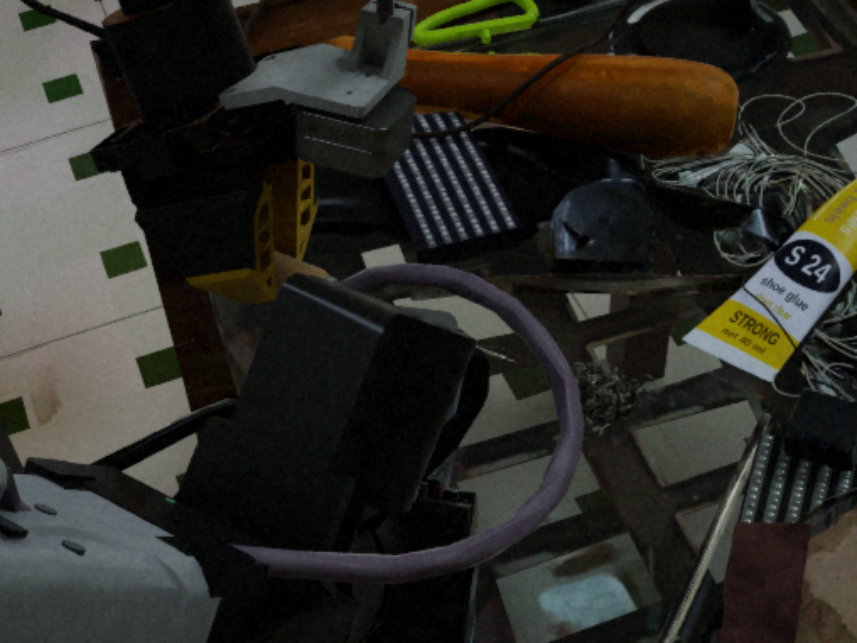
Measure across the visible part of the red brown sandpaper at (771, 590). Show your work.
Physical span ~ 3.1 cm
Edge pixels: (724, 584), (801, 594)
Span in the image = sqrt((801 - 724)**2 + (594 - 584)**2) = 78 px
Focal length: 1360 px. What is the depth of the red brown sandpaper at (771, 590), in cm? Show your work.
Distance = focal length * physical span / span in the image = 1360 * 3.1 / 78 = 54.1 cm
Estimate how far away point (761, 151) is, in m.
0.741
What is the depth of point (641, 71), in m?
0.735
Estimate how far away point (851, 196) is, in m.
0.687
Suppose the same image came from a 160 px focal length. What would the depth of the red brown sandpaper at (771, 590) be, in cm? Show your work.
Distance = focal length * physical span / span in the image = 160 * 3.1 / 78 = 6.4 cm
